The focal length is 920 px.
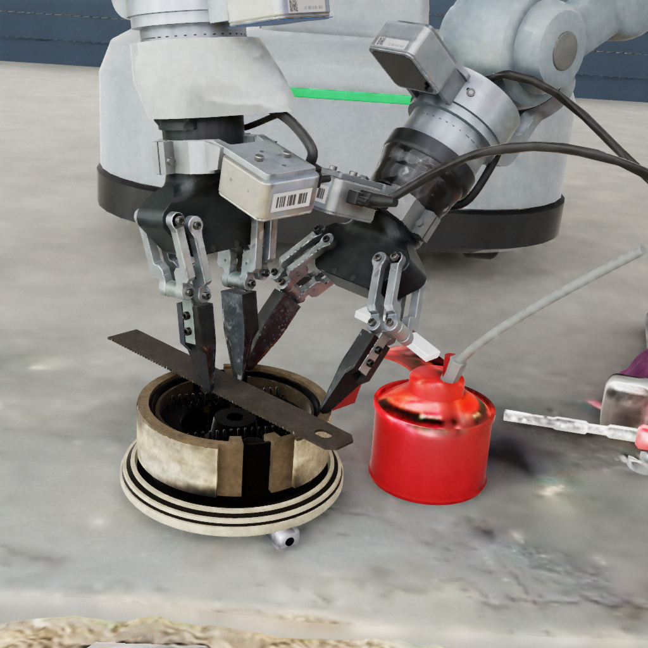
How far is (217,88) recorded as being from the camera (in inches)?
20.30

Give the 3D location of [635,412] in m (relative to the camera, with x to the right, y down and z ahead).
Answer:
(0.248, 0.071, 0.734)

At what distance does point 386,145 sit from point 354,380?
6.58 inches

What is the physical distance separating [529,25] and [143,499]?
15.79 inches

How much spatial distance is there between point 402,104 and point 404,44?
0.416 metres

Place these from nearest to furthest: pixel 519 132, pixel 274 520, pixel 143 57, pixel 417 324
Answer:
pixel 143 57
pixel 274 520
pixel 417 324
pixel 519 132

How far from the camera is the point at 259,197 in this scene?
19.51 inches

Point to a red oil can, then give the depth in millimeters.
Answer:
(440,429), 613 millimeters

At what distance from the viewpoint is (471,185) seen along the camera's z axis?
64.0 cm

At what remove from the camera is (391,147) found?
24.84 inches

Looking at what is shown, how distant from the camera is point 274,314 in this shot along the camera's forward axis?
65.4 centimetres

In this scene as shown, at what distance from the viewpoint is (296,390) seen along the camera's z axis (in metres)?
0.640

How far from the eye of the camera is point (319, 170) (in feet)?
1.751

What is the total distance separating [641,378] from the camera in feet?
2.478

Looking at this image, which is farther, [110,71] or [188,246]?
[110,71]

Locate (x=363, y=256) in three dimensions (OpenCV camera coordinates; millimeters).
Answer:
(27, -46, 625)

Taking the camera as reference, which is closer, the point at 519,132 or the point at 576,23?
the point at 576,23

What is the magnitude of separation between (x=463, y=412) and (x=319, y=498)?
11.9cm
